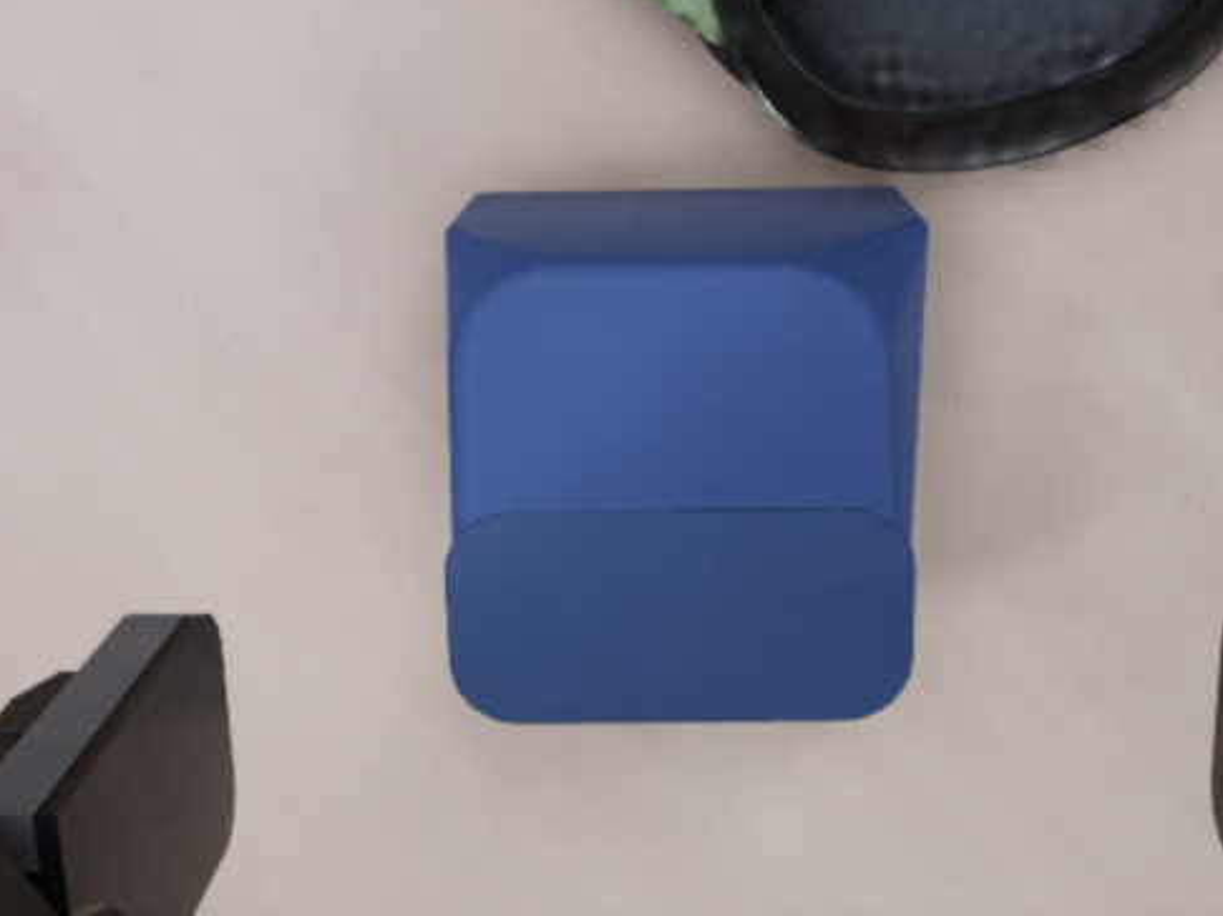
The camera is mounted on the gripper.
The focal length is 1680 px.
true width of the blue block = 6.0 cm
distance from camera to the blue block = 20.9 cm
